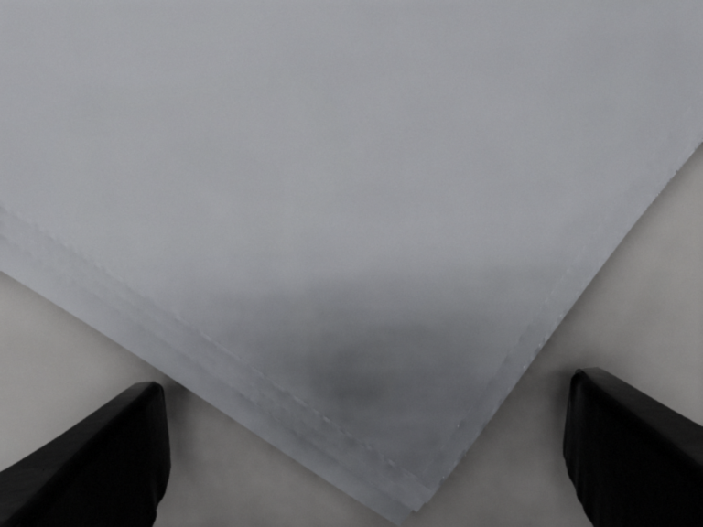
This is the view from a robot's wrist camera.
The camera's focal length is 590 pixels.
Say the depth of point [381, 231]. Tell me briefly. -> Maybe 4.4 inches.
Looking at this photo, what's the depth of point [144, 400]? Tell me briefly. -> Estimated at 4.4 inches.
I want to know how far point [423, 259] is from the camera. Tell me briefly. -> Looks like 4.4 inches.
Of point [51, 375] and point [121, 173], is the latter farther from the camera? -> no
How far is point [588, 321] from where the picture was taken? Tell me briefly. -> 5.1 inches, roughly.
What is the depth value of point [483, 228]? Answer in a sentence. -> That's 4.4 inches.
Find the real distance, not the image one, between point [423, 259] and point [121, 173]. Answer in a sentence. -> The distance is about 2.3 inches.
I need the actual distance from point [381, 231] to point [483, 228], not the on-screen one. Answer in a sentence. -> It comes to 0.8 inches.
